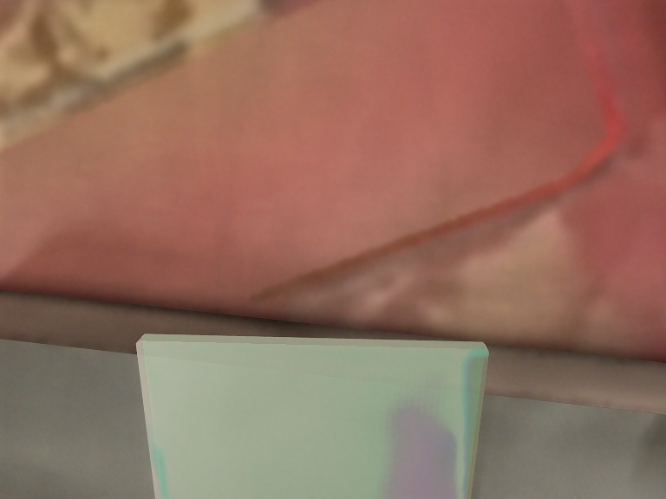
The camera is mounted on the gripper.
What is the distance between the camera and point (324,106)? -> Point (324,106) sits 106 millimetres from the camera.
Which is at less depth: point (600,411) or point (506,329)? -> Between point (600,411) and point (506,329), the one more in the foreground is point (600,411).
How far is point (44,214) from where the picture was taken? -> In camera coordinates, point (44,214) has a depth of 118 millimetres.
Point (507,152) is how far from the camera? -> Judging by eye, point (507,152) is 107 millimetres from the camera.
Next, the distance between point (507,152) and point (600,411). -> Taking depth into account, point (507,152) and point (600,411) are 60 millimetres apart.
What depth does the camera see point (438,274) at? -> The camera is separated from point (438,274) by 117 millimetres.
